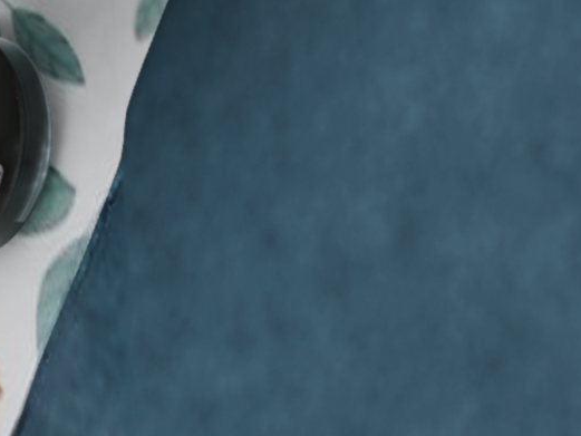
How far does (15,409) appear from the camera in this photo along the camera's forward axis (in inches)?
53.65

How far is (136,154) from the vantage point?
1.331 m

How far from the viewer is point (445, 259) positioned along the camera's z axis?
1221mm

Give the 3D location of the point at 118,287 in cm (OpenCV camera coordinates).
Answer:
(-6.1, 2.4, 133.1)

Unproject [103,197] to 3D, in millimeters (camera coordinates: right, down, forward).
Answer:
(-67, -7, 1341)

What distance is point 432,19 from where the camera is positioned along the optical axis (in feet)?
4.056

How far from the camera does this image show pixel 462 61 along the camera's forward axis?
1225mm

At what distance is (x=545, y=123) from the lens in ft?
3.925

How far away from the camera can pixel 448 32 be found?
1.230 meters

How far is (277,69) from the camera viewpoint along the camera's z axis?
1.285 metres

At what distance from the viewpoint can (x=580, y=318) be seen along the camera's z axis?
1178mm

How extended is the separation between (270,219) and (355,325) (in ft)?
0.184

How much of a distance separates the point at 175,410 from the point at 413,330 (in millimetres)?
114

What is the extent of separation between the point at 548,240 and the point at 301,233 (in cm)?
11.0

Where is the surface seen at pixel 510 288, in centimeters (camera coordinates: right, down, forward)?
(7.0, 2.2, 120.0)
